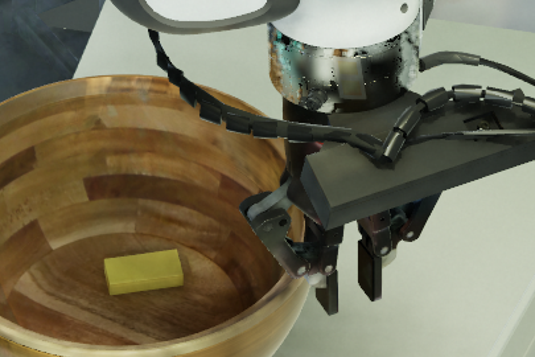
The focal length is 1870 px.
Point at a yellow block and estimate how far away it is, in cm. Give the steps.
Position in the image: (165, 262)
Opposite edges: (105, 277), (181, 267)
Apparent span = √((181 − 105)² + (277 − 267)²) = 77 px
True span ≈ 6.2 cm
Depth = focal length × true span ÷ apparent span = 1870 × 6.2 ÷ 77 = 150.6 cm
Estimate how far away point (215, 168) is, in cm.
151.1
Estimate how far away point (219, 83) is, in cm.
172.8
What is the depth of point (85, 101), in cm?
149.9
